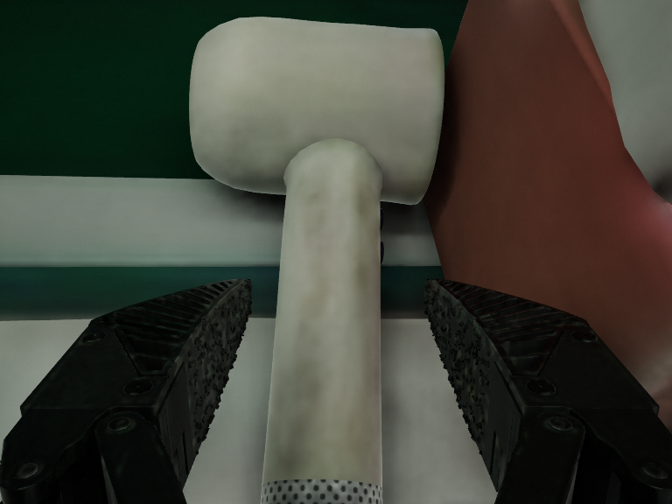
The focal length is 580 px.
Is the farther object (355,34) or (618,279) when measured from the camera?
(355,34)

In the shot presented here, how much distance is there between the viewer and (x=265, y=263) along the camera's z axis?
0.863 ft

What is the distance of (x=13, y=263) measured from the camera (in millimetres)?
248

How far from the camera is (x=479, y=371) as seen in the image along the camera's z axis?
0.133 m

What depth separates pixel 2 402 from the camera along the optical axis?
21.4 centimetres

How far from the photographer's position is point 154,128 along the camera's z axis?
0.305 metres

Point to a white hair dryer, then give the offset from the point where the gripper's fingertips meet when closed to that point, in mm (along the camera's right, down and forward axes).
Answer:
(327, 131), offset (-4, -61, 47)

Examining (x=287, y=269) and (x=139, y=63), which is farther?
(x=139, y=63)

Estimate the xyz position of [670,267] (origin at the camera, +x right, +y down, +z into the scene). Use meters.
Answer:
(0.074, 0.003, 0.129)

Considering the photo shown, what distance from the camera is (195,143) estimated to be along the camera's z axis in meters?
0.245

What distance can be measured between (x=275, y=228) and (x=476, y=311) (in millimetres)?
150

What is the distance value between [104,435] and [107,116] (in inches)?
9.75

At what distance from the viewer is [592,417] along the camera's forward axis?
0.100 meters

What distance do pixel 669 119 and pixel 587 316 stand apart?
0.193 feet

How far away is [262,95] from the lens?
228mm

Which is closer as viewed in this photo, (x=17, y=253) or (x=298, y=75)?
(x=298, y=75)

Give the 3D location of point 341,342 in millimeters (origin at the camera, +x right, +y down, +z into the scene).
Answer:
(2, 30, 194)
